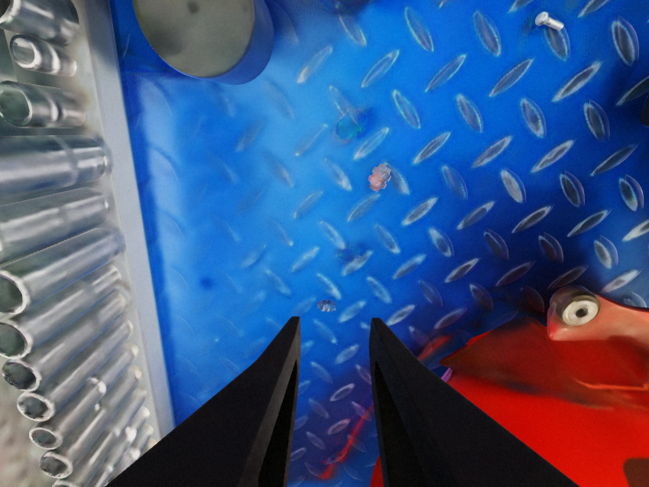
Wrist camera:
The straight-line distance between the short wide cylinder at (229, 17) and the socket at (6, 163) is 4.7 in.
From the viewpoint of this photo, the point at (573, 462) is 6.3 in away.
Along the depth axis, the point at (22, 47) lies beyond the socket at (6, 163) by 1.0 in.
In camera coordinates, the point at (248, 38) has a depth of 6.4 in.
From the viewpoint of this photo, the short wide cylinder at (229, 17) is 6.3 in away.
